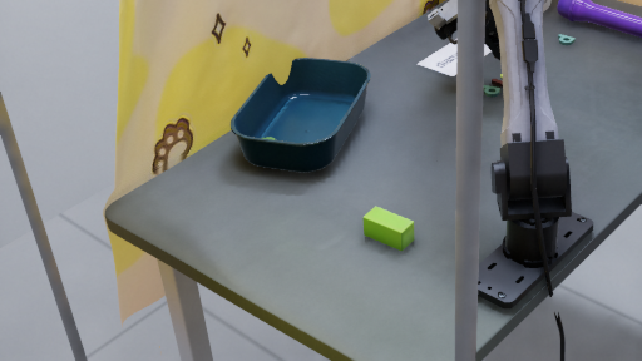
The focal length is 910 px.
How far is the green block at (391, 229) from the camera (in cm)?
120.2
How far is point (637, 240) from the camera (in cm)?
229.2
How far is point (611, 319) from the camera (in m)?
2.073
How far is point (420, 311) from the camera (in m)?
1.084
